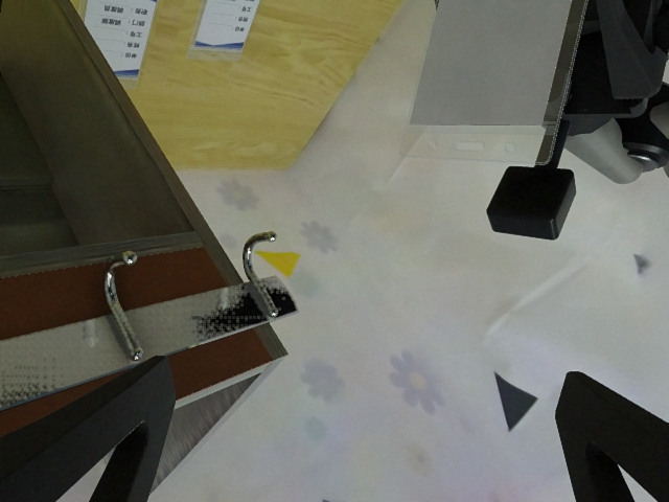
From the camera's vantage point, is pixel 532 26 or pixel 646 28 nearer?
pixel 532 26

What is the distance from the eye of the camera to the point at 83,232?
385mm

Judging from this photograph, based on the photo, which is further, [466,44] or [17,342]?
[466,44]

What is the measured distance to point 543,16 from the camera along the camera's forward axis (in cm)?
21.8

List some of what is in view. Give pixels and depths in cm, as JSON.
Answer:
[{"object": "white id card", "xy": [478, 78], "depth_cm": 23.1}]

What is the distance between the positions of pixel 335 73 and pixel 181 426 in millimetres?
603

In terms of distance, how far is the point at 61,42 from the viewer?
1.188 ft

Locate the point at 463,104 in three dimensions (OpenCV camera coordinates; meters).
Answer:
(0.062, -0.070, 0.234)

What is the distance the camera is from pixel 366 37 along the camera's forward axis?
74.2 centimetres

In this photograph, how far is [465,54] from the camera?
0.238m

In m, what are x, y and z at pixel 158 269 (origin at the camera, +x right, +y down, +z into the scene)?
(-0.091, 0.009, 0.252)

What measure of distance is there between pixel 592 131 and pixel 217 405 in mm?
304

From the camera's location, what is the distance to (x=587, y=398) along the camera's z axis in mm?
98

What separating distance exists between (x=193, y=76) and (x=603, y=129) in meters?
0.476

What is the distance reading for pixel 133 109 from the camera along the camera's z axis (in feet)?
1.068

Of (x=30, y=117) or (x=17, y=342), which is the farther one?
(x=30, y=117)

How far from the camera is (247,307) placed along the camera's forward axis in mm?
266

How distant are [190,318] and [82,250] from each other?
0.061 meters
